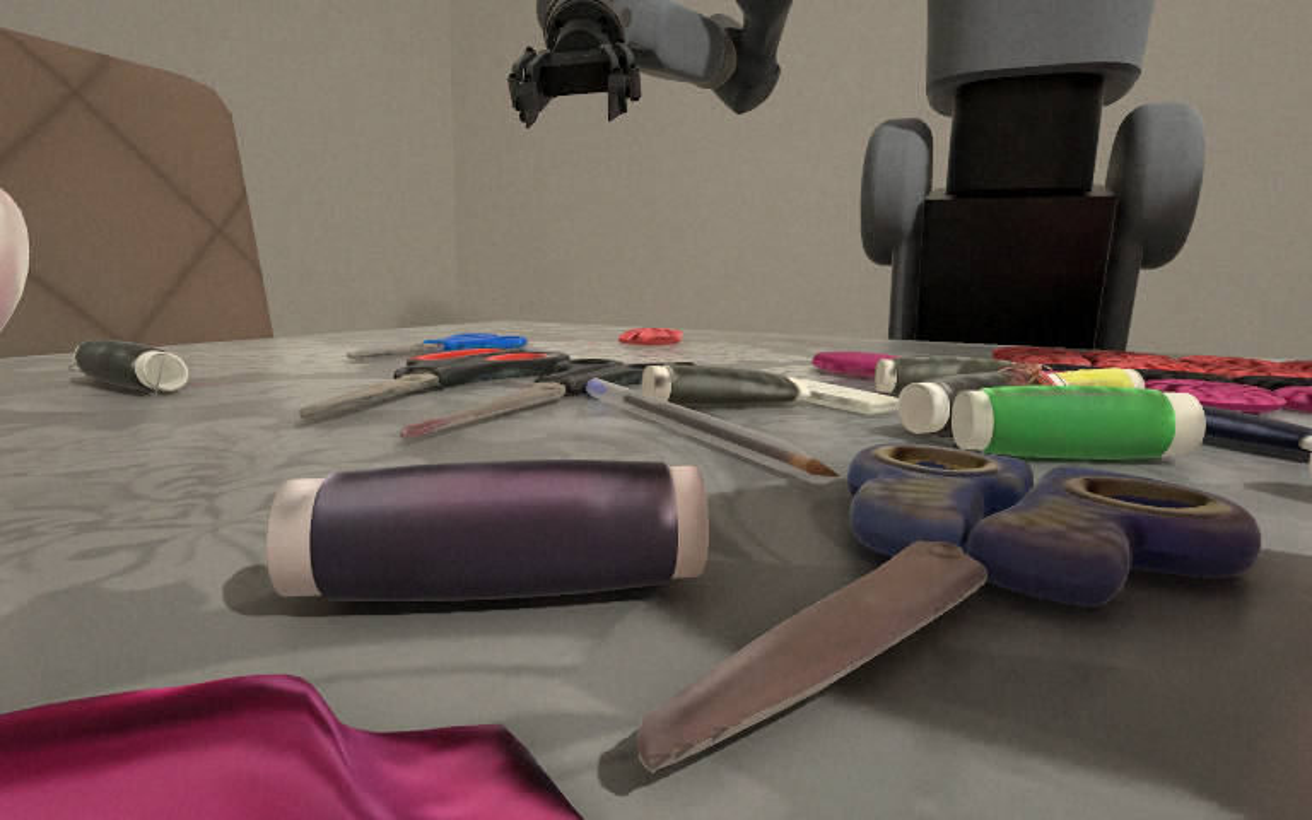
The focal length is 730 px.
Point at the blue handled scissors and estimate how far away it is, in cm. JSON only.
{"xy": [1142, 520], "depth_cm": 11.8}
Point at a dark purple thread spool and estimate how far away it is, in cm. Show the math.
Location: (436, 549)
Edge pixels: (266, 538), (708, 521)
Size in pixels = sqrt((708 - 266)^2 + (538 - 521)^2) = 442 px
True size: about 5.8 cm
Depth = focal length * true size / size in pixels = 730 * 5.8 / 442 = 9.6 cm
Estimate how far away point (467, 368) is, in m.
0.307
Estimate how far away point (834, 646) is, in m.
0.082
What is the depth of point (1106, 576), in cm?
10.2
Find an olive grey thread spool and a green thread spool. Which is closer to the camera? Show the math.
Olive grey thread spool: pixel (740, 383), depth: about 26.3 cm
Green thread spool: pixel (1140, 412), depth: about 19.0 cm
Comparison: 19.0 < 26.3
Answer: green thread spool
